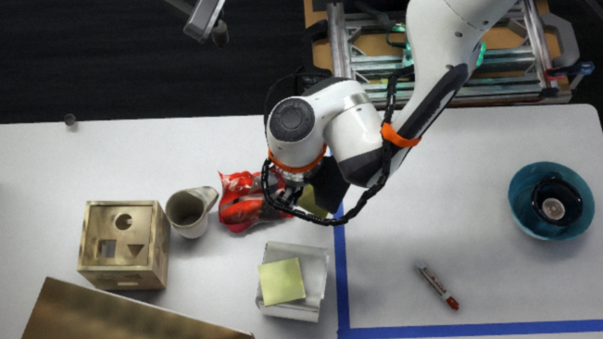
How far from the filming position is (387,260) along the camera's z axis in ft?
4.434

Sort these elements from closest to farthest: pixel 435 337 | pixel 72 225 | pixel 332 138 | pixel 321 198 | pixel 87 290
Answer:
pixel 332 138
pixel 321 198
pixel 87 290
pixel 435 337
pixel 72 225

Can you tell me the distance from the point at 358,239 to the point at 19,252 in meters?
0.719

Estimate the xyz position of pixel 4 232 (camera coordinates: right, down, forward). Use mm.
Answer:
(-639, 136, 1378)

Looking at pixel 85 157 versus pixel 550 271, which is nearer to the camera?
pixel 550 271

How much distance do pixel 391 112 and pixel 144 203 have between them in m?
0.560

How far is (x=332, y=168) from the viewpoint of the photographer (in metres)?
1.115

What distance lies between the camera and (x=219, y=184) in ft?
4.672

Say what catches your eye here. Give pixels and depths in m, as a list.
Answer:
- round tapered container (186,221): 1.384 m
- wooden shape sorter box (157,281): 1.269 m
- marker (423,272): 1.324 m
- white container (316,271): 1.198 m

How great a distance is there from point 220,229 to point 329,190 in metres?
0.367

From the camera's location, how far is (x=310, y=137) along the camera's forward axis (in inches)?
37.83

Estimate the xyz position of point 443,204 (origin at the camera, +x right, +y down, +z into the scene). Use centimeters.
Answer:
(30.8, 7.6, 140.4)

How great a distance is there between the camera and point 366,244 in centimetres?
136.7

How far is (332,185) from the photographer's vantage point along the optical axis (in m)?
1.106

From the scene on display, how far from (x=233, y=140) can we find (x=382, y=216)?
377 millimetres

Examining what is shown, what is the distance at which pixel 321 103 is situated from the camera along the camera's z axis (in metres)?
0.978

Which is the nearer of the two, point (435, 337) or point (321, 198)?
point (321, 198)

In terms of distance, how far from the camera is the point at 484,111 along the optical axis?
149.9 centimetres
